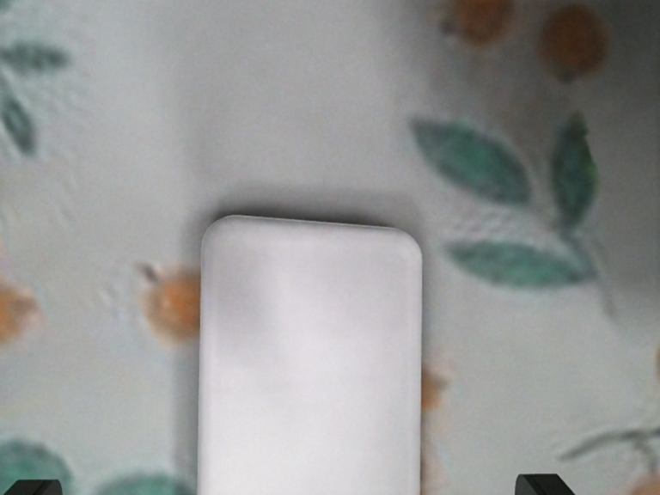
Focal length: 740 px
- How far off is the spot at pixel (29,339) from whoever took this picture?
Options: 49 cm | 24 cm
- 24 cm
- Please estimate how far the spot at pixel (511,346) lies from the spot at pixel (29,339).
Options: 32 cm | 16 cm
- 16 cm
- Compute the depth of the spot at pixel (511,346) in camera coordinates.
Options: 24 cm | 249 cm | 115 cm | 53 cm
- 24 cm
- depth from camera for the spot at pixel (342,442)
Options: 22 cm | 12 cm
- 22 cm
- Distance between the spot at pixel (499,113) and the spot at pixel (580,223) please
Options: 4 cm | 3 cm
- 4 cm
